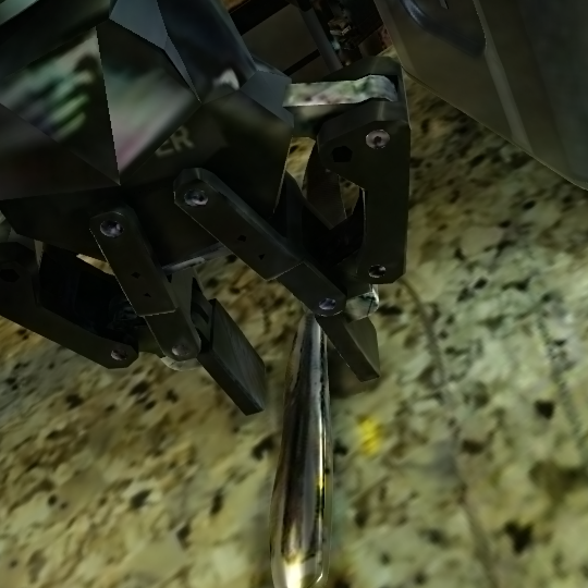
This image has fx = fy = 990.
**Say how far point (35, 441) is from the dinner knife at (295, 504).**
135 mm

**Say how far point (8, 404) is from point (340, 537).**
180 mm

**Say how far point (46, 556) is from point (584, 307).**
197 mm

